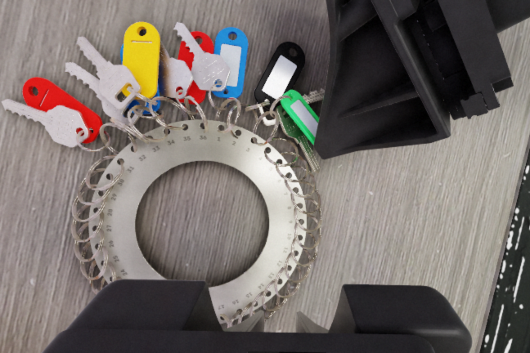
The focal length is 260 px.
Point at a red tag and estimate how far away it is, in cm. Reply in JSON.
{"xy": [208, 46], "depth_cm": 17.4}
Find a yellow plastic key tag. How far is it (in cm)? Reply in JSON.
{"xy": [139, 60], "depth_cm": 16.2}
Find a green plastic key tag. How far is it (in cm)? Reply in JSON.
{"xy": [298, 113], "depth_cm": 17.1}
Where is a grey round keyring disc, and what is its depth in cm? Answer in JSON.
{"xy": [122, 257], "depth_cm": 16.6}
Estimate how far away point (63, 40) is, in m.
0.17
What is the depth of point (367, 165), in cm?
20.1
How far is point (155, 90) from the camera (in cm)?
16.2
